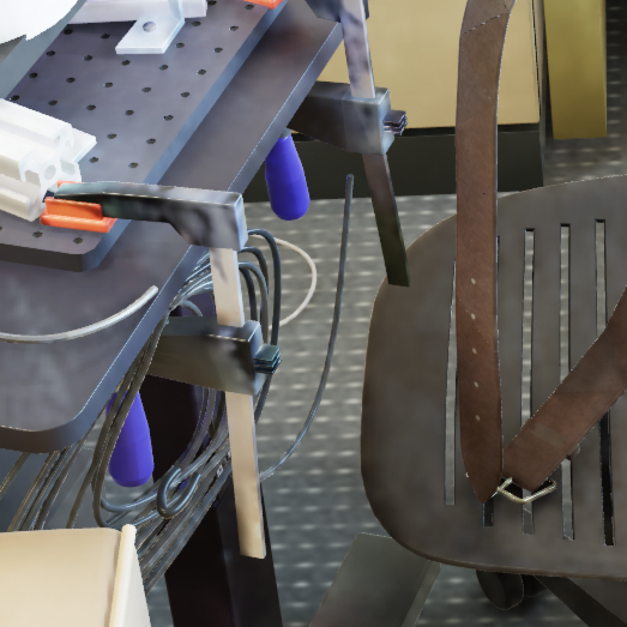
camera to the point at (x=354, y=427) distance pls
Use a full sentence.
The range from the camera to the point at (x=354, y=427) is 2.58 metres.
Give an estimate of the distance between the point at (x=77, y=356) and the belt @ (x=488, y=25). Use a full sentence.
The point at (x=77, y=356) and the belt @ (x=488, y=25) sit about 0.30 metres from each other.
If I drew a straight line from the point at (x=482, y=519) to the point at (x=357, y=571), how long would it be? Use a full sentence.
distance from the point at (x=482, y=519) to the point at (x=357, y=571) is roughly 0.49 metres
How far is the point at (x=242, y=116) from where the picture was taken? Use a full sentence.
Seen from the camera, the point at (x=242, y=116) lies at a depth of 1.76 metres.
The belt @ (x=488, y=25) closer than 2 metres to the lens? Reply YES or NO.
YES
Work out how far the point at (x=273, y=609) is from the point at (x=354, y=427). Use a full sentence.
The real-world distance between the point at (x=273, y=609) and the point at (x=354, y=427) is approximately 0.57 metres.
